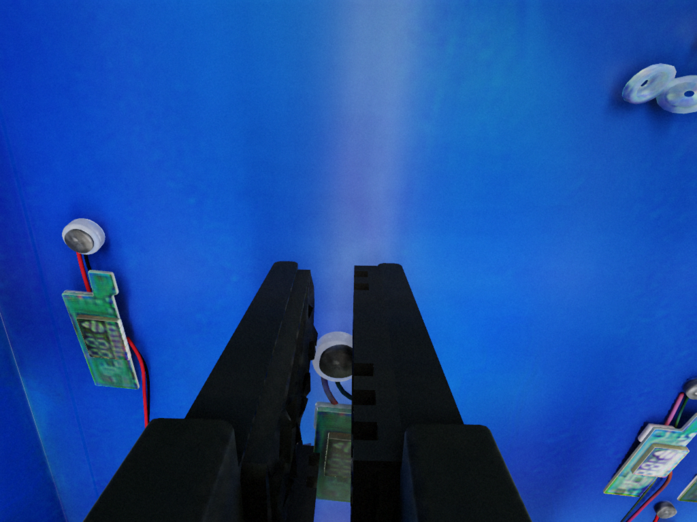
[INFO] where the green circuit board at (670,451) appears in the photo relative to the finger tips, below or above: Below.
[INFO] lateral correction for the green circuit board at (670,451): 4 in right.
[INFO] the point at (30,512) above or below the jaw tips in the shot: Below.
